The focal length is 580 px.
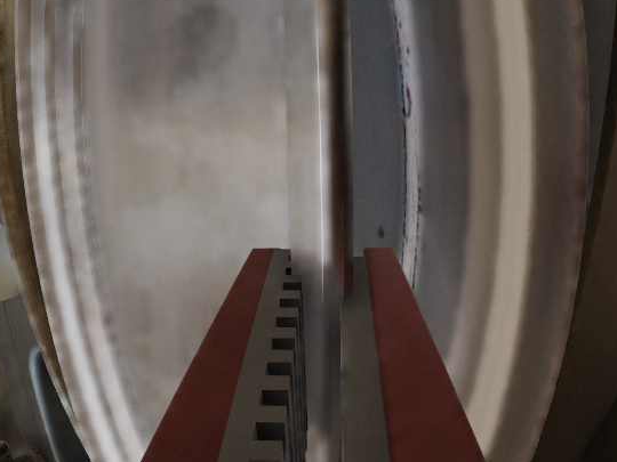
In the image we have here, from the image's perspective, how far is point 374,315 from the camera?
0.179ft

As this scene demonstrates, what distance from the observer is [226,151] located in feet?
0.443

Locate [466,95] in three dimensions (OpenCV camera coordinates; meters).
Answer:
(0.034, -0.029, 0.118)

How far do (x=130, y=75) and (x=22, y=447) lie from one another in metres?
0.585

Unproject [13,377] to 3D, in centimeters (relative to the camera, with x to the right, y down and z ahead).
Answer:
(-30.9, 14.8, 53.4)

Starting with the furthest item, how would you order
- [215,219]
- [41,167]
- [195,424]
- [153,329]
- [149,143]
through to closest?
[41,167] > [153,329] > [149,143] > [215,219] > [195,424]

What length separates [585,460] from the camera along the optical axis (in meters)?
0.296

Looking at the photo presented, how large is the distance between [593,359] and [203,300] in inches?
6.07

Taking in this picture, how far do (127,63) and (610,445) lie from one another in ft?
1.103

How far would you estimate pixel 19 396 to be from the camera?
54.2 cm

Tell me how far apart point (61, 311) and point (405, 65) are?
0.835ft

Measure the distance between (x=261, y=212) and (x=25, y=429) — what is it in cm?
57.9

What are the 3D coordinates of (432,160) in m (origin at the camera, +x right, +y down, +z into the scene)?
(0.029, -0.017, 0.131)

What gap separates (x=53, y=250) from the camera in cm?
30.1

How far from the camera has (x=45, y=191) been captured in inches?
11.54

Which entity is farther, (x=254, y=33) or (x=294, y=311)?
(x=254, y=33)

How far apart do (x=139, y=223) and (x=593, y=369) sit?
19.1 cm

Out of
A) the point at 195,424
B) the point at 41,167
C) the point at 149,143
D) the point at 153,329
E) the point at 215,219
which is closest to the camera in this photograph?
the point at 195,424

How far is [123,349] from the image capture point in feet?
0.899

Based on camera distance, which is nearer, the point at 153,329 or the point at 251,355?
the point at 251,355

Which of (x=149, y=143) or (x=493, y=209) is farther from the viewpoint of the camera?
(x=149, y=143)

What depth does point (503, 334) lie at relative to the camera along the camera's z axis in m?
0.111

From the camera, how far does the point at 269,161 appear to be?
0.119 metres
